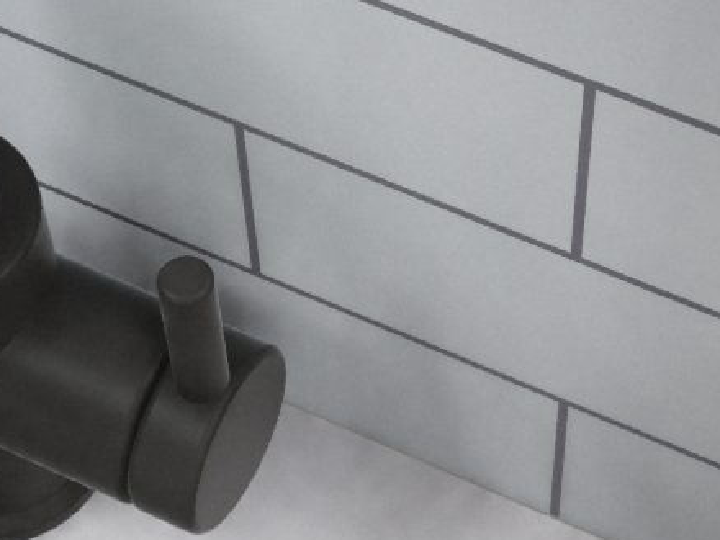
I want to know how far point (429, 414) is from the tap lever at (171, 462).
Answer: roughly 5.3 cm
How far back from the lens is point (429, 414)?
Answer: roughly 36.9 cm
I want to know how far point (153, 408) is from the camera.
Answer: roughly 33.1 cm
Let me know the depth of the tap lever at (171, 462).
Answer: roughly 33.0 cm
